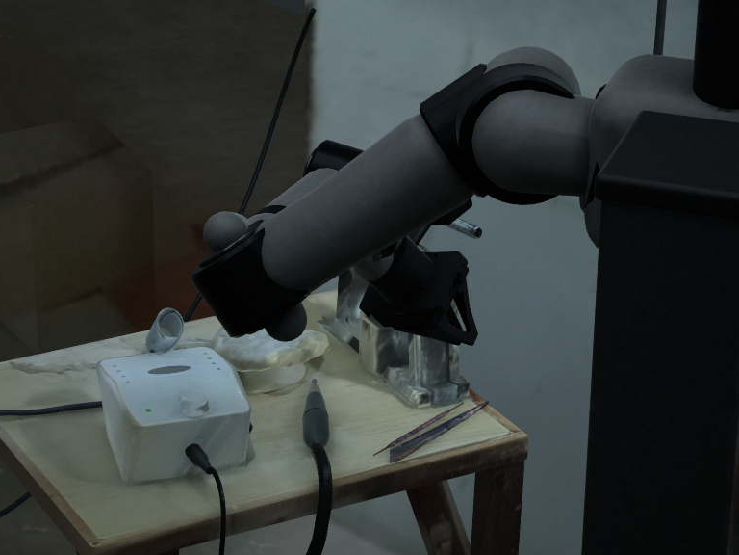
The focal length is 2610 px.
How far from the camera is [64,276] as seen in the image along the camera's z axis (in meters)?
4.123

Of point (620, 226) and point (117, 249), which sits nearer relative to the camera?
point (620, 226)

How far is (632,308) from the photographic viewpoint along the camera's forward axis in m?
1.732

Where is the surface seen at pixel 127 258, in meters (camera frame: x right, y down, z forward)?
(-0.390, -0.030, 4.193)

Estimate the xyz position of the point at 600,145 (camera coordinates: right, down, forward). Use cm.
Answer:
(16.4, -9.3, 185.3)

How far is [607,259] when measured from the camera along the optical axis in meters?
1.724

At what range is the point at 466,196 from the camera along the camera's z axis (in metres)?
2.015

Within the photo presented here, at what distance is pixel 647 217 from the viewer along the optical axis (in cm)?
170.2

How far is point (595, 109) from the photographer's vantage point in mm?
1857

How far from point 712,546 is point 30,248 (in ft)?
7.949

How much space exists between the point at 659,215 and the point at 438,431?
0.975m

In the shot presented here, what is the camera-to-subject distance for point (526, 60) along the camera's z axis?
197.7 centimetres

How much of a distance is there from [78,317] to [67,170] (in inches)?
9.31

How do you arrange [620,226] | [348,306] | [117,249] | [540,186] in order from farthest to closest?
1. [117,249]
2. [348,306]
3. [540,186]
4. [620,226]

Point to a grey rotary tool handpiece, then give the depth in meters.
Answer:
(317, 405), 2.647 meters

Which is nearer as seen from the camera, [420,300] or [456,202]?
[456,202]

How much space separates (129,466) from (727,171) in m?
0.990

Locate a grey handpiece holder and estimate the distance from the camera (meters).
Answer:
[172, 331], 2.635 meters

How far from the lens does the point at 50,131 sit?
4312 mm

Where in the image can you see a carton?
(88, 272)
